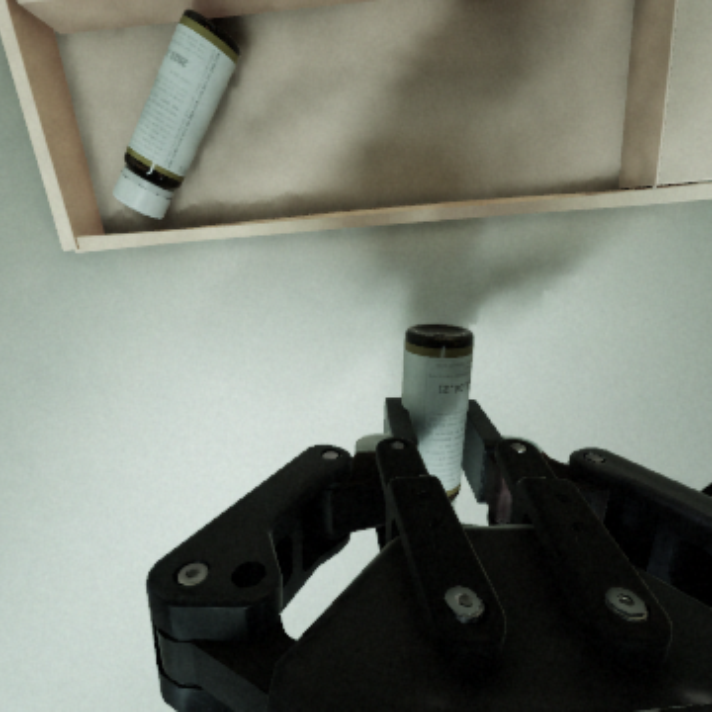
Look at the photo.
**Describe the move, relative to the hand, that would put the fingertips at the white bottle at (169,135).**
4 inches to the left / 4 inches up / 2 inches forward.

